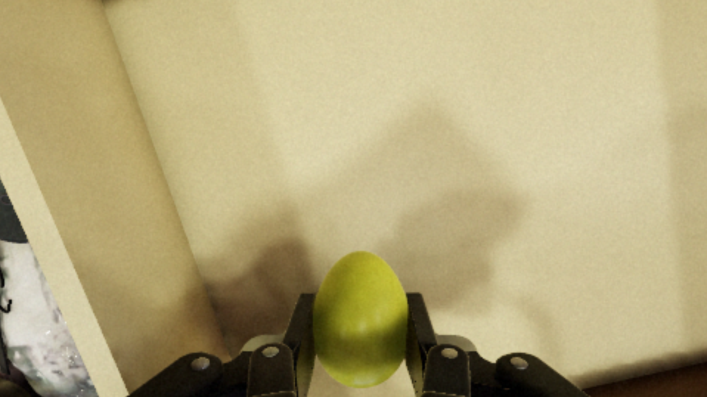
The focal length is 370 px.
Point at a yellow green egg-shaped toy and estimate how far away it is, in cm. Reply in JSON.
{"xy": [359, 334], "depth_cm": 12.6}
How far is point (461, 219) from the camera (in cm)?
18.0
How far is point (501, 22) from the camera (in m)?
0.161
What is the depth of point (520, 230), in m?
0.180
